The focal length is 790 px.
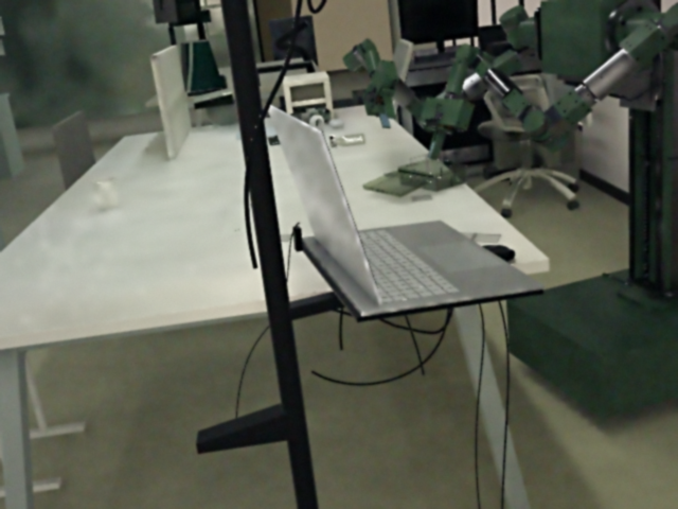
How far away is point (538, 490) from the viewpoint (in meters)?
2.02

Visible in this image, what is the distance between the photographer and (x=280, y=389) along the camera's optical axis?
118.9 cm

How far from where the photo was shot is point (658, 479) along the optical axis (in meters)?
2.00

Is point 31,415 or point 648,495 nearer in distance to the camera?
point 648,495

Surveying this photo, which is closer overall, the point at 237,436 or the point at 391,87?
the point at 237,436

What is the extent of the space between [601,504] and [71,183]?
2286 millimetres

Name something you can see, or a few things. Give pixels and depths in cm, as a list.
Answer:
- open laptop (389, 260): 122.7 cm
- clear grey-green hinged box (457, 174): 204.8 cm
- paper cup (104, 189): 227.1 cm

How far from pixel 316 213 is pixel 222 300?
12.39 inches

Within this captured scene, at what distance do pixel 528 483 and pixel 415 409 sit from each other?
504 mm

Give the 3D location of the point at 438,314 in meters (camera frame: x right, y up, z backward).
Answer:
(0.400, -0.242, -3.171)

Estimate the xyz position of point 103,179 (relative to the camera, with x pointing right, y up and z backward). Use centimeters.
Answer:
(-69.9, 22.1, -232.7)

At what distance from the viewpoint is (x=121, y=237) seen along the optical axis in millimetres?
1979

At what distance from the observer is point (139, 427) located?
2.57 meters

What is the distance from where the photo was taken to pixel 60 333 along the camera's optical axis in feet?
4.68

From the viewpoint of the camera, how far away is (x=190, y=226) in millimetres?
1998

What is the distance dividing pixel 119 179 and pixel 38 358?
97.7 centimetres

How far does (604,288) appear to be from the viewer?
257.5 cm

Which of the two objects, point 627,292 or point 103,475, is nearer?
point 103,475
